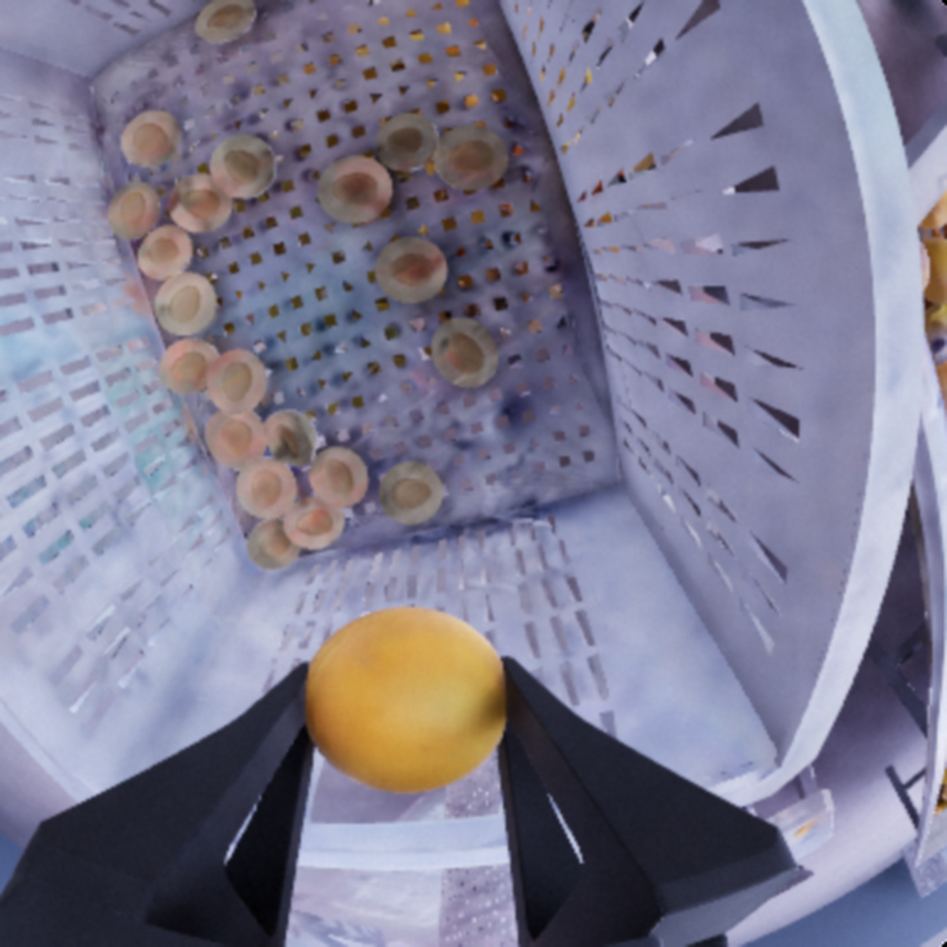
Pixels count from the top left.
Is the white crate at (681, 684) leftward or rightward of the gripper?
right
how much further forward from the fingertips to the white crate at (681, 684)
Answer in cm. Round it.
6 centimetres
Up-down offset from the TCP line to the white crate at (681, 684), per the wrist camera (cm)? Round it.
8 centimetres down
